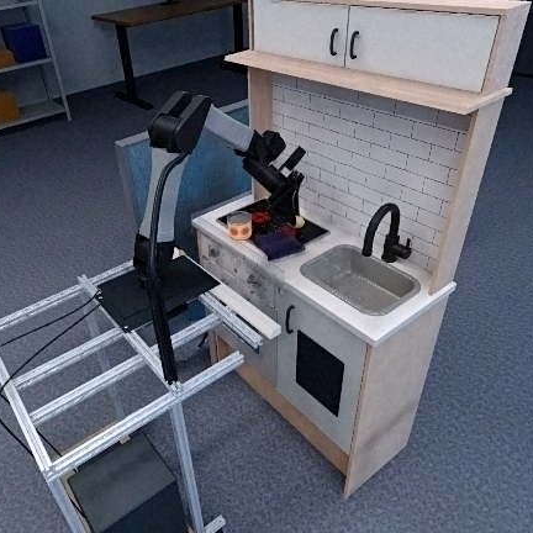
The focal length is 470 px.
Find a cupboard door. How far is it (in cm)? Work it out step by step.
Position in the image: (417, 58)
Edges: (346, 42), (490, 54)
Size in the image = √((490 - 346)² + (54 - 42)²) = 144 px
Actual size ≈ 26.8 cm
Depth = focal length · actual size / size in the image = 470 · 26.8 / 144 = 87.5 cm
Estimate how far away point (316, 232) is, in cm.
125.2
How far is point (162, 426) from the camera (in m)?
1.547
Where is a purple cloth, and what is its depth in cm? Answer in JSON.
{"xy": [268, 243], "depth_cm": 121.9}
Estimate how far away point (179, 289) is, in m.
1.076
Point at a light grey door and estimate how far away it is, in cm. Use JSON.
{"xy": [304, 363], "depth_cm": 119.1}
